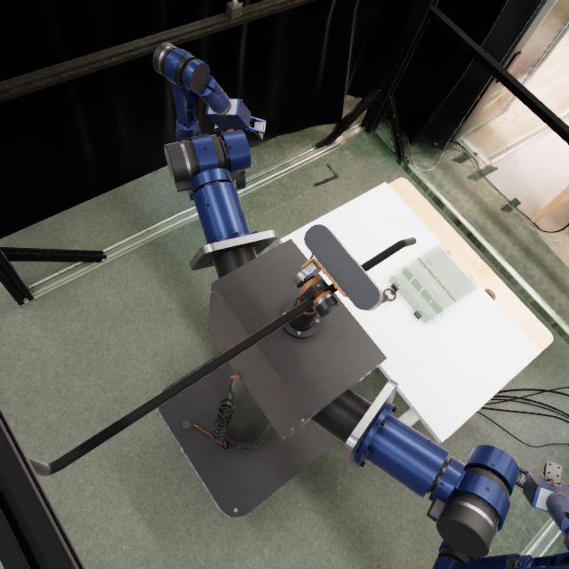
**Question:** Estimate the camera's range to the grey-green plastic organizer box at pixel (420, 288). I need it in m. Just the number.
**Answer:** 1.62

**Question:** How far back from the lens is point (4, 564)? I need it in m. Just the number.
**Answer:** 0.36

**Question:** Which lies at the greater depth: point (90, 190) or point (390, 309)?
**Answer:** point (90, 190)

